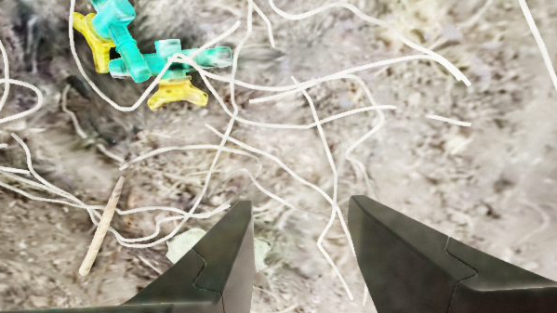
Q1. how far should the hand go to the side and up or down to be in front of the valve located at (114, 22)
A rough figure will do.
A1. left 12 centimetres, up 5 centimetres

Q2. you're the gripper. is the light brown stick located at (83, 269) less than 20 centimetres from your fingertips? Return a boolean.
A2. false

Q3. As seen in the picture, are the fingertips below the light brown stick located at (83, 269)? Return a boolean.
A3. false

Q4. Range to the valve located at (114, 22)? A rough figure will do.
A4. 27 centimetres

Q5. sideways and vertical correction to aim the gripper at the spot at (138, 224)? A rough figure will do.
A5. left 13 centimetres, down 13 centimetres

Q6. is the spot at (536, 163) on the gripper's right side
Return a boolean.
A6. true

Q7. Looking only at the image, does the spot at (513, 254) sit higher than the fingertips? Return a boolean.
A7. false

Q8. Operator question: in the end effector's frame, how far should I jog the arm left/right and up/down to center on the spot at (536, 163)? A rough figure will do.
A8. right 21 centimetres, down 5 centimetres

